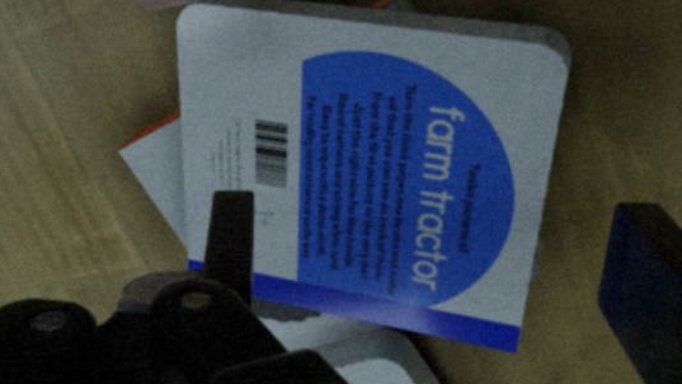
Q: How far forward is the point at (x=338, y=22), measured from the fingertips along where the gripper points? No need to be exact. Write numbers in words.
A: Seven centimetres.
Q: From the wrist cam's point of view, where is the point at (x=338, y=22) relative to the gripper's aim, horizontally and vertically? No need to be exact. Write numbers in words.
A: One centimetre left; two centimetres up.
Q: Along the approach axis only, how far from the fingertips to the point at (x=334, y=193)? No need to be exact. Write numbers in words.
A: Eight centimetres.
